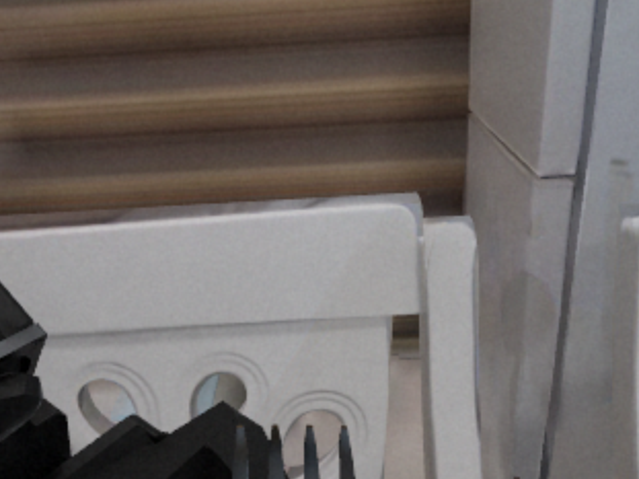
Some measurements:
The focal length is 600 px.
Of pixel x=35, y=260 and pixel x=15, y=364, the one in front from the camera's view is pixel x=15, y=364.
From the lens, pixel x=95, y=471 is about 173 millimetres away.
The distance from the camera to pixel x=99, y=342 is 358 millimetres.
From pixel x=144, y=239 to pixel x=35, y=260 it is 63 millimetres.
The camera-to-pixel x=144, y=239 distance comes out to 335 millimetres.
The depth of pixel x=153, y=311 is 341 millimetres.
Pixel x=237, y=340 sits 355 millimetres from the camera.
